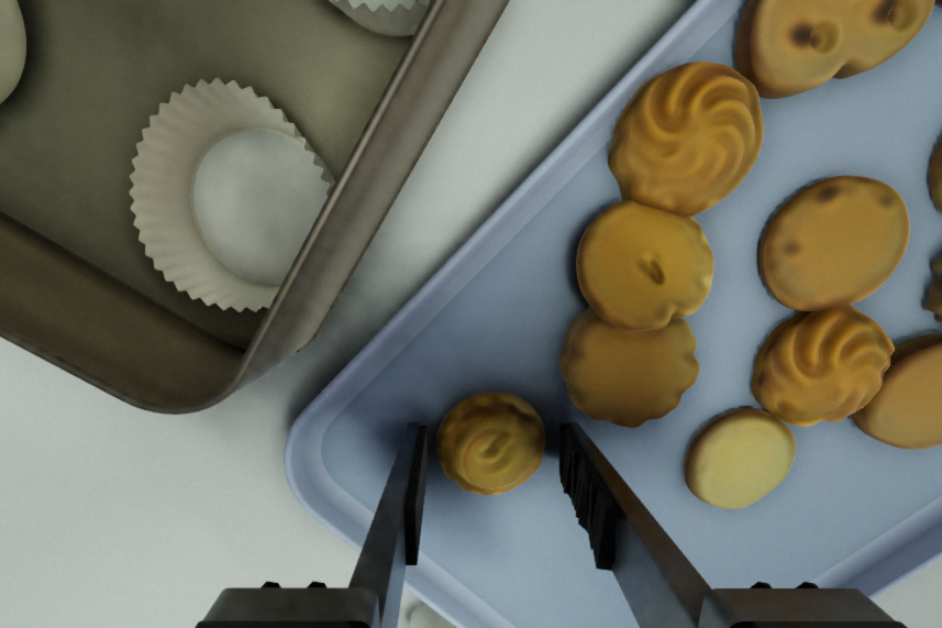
### Project the fingertip-to-paper baking cup at pixel [254, 189] vector onto the approach axis: how long is it? Tell me briefly.
Something like 0.6cm.

### What's the spacing between the jaw tips and the spot at [57, 449]? Tell me briefly.
Approximately 17.7cm.

### Looking at this photo, what's the depth of the spot at [57, 562]? Tell me briefly.
Approximately 17.7cm.

### Looking at this frame, how far are the fingertips from the spot at [540, 133]? Tell me briefly.
Around 11.0cm to the spot at [540, 133].

### I'm aiming for the paper baking cup at pixel [254, 189]: left or right from here? Tell me briefly.
My answer: left.

